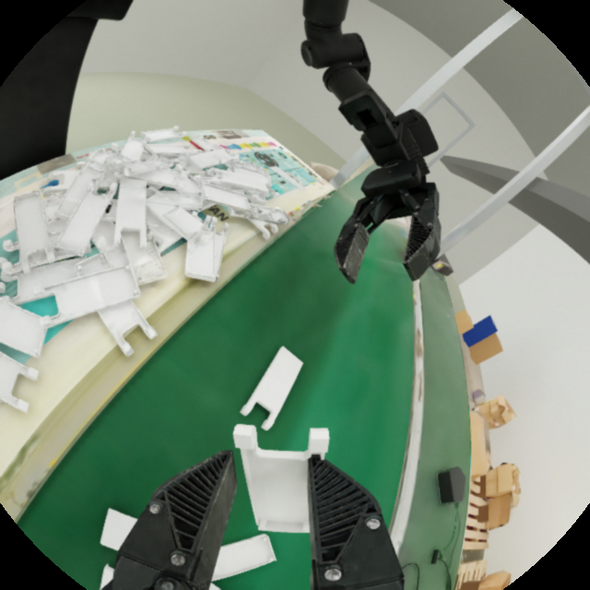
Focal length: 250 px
**What's the distance to the point at (145, 147) from the camera position (cm)?**
30.1 cm

**please estimate depth for the cover at (280, 483)
Use cm.**
10.6 cm

**Tell me by how much the point at (339, 52) is farther from the camera than the point at (159, 427). Use cm.**
13.6 cm

**Of the two, the point at (28, 211) and the point at (202, 497), which one is farther back?**
the point at (28, 211)

**If I drew a straight line from the point at (28, 211) to the point at (202, 497), how long would it be (cm)?**
31.9 cm

**The point at (205, 274) closer than the point at (410, 395)? True or false?**
true

